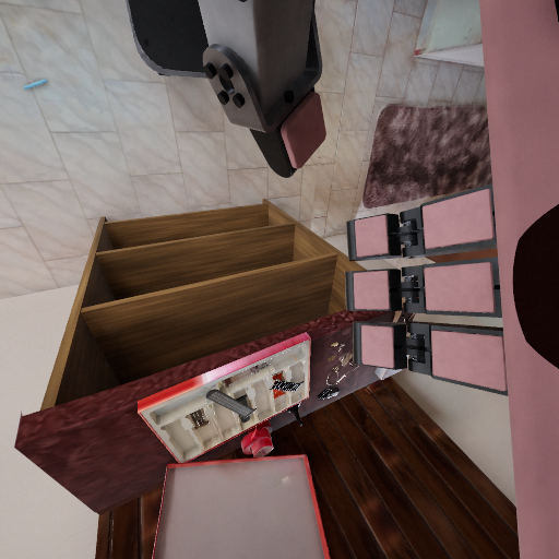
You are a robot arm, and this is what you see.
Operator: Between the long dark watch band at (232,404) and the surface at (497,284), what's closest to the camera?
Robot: The surface at (497,284) is the nearer one.
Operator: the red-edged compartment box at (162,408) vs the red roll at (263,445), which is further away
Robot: The farther one is the red roll.
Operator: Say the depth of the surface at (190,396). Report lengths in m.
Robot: That's 0.465 meters.
